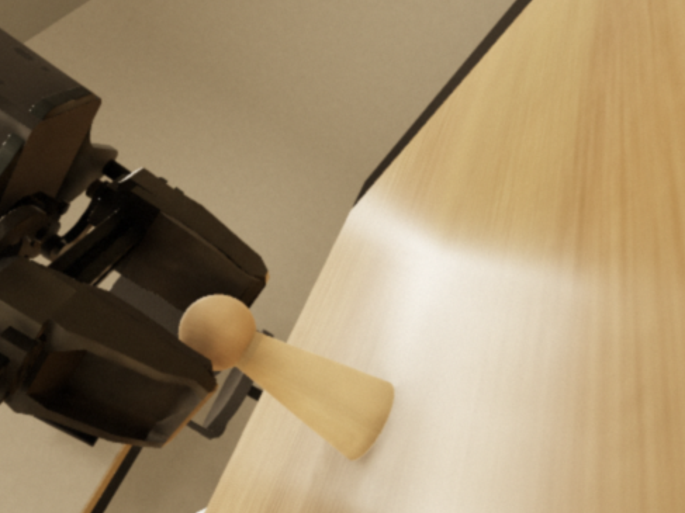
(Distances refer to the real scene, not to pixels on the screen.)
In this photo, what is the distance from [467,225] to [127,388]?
111mm

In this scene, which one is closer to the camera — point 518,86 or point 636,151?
point 636,151

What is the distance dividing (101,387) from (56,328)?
24mm

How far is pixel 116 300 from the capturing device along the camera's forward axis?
0.123 meters

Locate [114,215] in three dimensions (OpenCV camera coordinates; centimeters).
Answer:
(-6.4, -1.1, 15.7)

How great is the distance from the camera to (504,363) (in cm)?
11.3

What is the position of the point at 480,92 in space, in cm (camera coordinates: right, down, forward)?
(6.8, -8.1, 27.2)

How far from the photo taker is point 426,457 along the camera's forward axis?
0.390ft

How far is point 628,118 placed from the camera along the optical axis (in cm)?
12.5

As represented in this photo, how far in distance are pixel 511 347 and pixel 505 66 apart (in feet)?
0.597

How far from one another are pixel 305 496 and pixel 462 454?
79mm

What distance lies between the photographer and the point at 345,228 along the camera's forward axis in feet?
1.350

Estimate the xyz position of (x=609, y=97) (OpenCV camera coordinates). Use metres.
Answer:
(0.068, -0.040, 0.140)

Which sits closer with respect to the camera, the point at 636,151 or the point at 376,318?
the point at 636,151

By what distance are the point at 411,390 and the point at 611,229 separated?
0.066 m

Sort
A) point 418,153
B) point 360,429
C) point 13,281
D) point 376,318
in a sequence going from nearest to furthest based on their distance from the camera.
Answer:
point 13,281
point 360,429
point 376,318
point 418,153

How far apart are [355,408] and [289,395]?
0.70 inches

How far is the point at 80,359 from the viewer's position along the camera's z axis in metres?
0.122

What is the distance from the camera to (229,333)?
0.141 metres

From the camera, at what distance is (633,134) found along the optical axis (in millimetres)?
119

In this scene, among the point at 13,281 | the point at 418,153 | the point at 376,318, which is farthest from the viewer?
the point at 418,153

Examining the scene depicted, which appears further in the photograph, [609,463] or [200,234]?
[200,234]

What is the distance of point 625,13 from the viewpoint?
0.534ft
